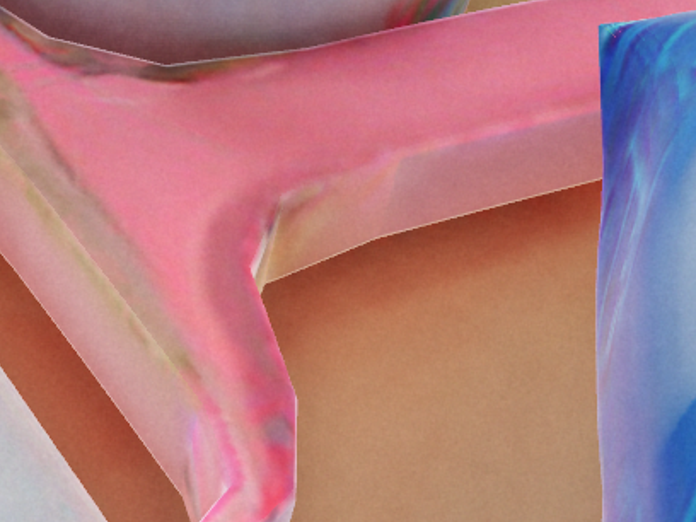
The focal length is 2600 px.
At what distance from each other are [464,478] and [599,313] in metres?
0.070

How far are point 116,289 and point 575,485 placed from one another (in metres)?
0.070

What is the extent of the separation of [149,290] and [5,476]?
1.08 inches

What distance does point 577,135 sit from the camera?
0.319 metres

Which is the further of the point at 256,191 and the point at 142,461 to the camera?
the point at 142,461

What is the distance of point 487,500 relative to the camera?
1.023 feet

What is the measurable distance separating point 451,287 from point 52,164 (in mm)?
66

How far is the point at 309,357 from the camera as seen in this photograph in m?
0.322

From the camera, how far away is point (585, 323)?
33.0cm

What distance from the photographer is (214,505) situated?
0.256 m

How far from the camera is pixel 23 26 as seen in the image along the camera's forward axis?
30.4cm

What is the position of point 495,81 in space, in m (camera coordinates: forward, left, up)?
(0.314, -0.018, 0.022)

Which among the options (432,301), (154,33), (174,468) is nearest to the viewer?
(174,468)

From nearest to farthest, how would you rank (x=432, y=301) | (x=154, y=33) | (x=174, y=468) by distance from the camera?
(x=174, y=468), (x=154, y=33), (x=432, y=301)

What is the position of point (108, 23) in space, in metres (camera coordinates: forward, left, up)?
(0.307, 0.028, 0.028)

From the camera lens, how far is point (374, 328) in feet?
1.070

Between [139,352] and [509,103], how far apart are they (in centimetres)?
6.3

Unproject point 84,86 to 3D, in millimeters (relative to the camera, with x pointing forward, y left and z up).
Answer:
(298, 30, 20)

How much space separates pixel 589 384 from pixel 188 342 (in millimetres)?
72

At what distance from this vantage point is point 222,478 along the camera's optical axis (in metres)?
0.260

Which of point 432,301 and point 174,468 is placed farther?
point 432,301

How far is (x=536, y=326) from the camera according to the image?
1.080ft
